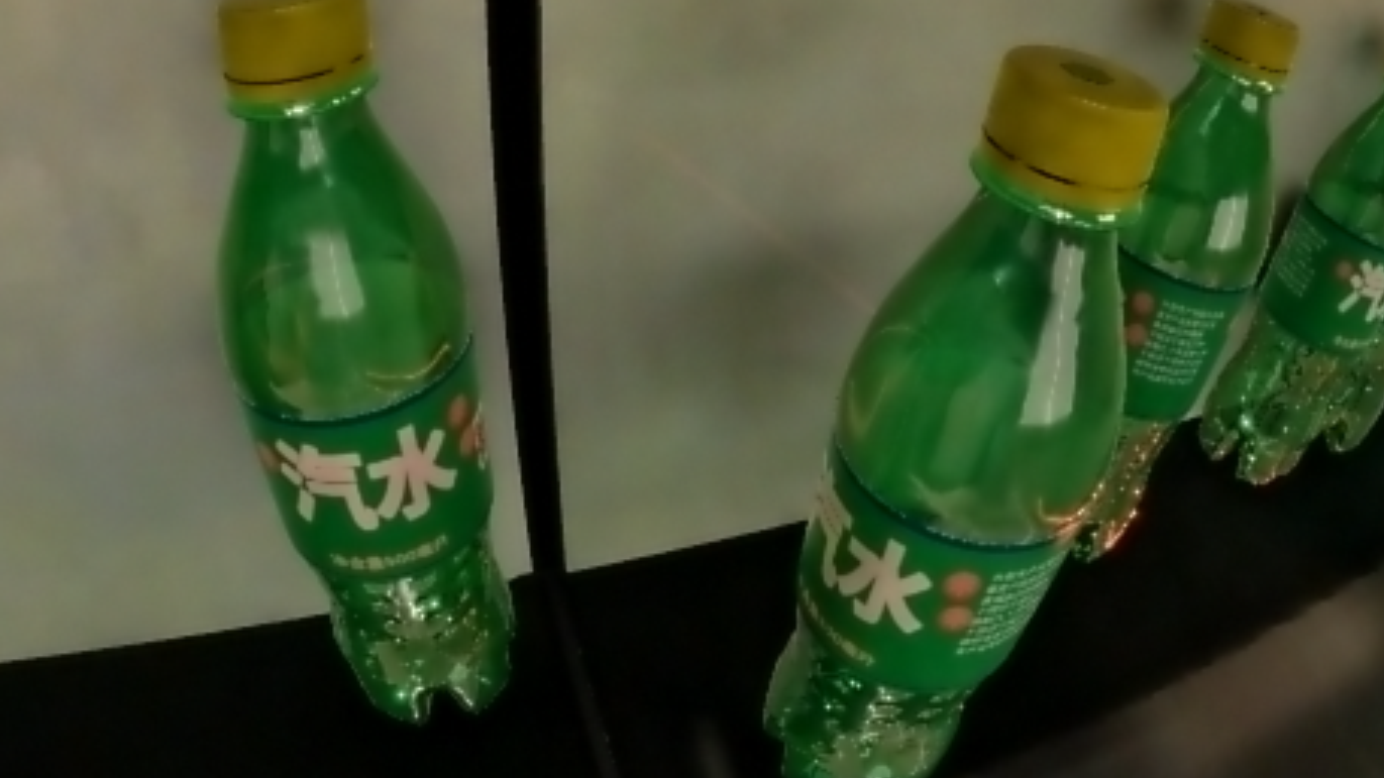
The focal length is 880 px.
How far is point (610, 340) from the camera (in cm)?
26.4
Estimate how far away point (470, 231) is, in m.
0.228
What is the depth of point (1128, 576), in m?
0.346
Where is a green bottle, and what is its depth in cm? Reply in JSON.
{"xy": [961, 501], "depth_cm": 15.9}
